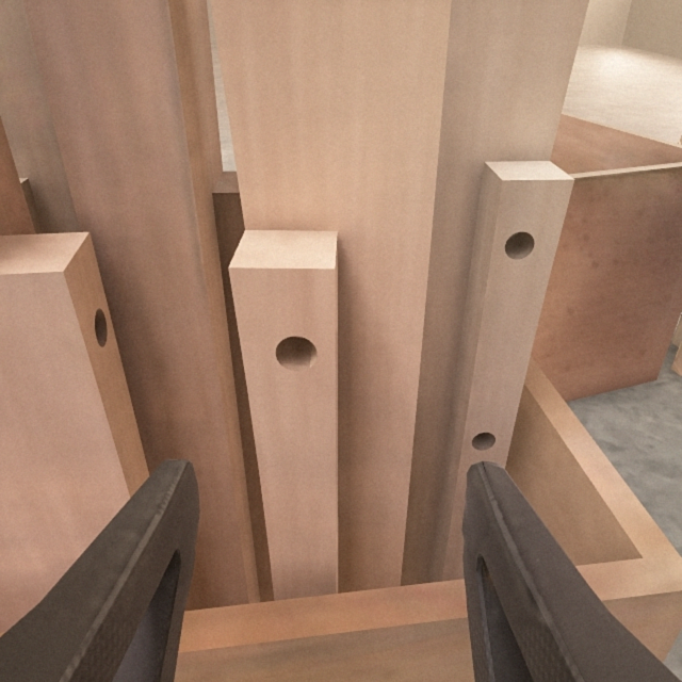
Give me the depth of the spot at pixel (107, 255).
Depth: 139 mm.
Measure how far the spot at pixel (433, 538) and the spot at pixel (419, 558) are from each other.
About 16 mm apart.
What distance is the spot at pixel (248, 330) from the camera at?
121 mm, roughly.
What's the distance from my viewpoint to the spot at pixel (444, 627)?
Looks like 149 mm.
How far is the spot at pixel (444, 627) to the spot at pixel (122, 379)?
approx 106 mm
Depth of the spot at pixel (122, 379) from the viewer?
It's about 147 mm away.
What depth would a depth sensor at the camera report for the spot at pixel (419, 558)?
That's 285 mm.
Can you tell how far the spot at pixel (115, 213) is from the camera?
Maybe 134 mm.
